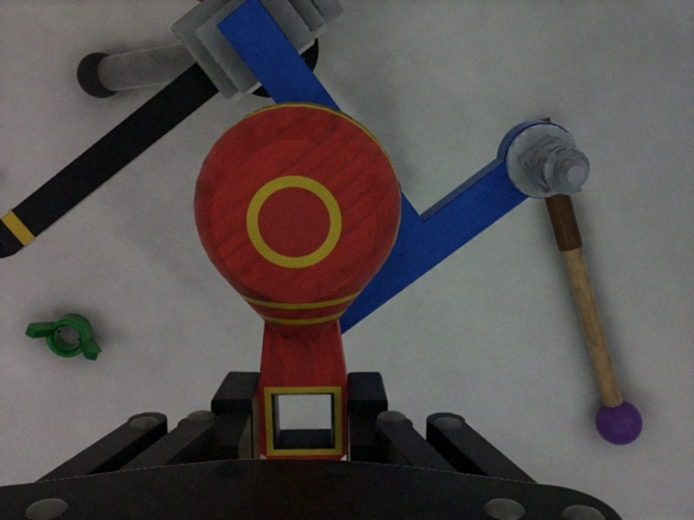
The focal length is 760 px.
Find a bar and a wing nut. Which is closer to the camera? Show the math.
Bar: at (183, 95), depth ≈ 21.2 cm
Wing nut: at (88, 347), depth ≈ 34.1 cm
Depths: 21.2 < 34.1
Closer to the camera: bar
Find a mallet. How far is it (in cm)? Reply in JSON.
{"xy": [621, 428], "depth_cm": 35.6}
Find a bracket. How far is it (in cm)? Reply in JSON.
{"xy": [426, 241], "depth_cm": 20.3}
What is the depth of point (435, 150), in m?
0.344
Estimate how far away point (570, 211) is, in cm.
34.1
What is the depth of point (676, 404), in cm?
37.9
